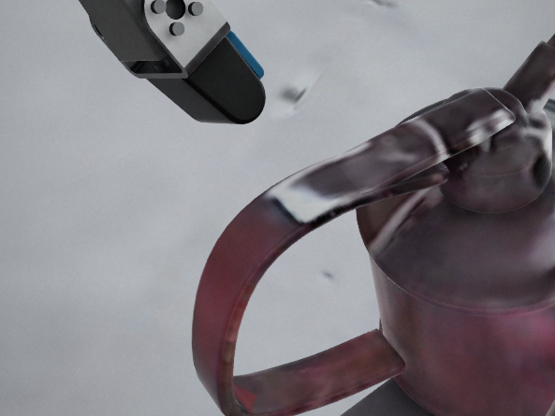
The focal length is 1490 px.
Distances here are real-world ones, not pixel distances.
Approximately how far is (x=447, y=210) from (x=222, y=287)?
0.242ft

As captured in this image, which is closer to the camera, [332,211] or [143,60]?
[332,211]

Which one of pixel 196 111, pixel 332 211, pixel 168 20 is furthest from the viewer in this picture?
pixel 196 111

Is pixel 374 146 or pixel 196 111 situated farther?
pixel 196 111

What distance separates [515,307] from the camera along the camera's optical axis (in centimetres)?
40.0

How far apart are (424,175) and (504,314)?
47 mm

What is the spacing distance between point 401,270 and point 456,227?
1.9cm

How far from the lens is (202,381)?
404 mm

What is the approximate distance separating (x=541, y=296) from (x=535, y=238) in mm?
16

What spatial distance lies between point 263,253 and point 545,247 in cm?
8.4

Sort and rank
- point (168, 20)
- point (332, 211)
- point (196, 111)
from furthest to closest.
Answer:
point (196, 111) → point (168, 20) → point (332, 211)

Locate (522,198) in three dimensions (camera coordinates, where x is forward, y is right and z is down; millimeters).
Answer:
(401, 66, -3)

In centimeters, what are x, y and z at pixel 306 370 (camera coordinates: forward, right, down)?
(43.2, 0.8, 4.7)

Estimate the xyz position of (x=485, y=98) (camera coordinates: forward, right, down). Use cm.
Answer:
(39.5, 5.5, -2.9)

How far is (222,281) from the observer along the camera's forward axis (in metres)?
0.373

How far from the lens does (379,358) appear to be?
17.34 inches

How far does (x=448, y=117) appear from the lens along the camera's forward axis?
0.390 m

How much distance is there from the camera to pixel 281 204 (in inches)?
14.58

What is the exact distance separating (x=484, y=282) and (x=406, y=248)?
0.079ft

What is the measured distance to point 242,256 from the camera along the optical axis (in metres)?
0.369

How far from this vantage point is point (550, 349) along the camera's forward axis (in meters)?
0.423

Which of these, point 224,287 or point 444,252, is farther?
point 444,252

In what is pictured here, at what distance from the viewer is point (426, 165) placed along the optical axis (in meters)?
0.382
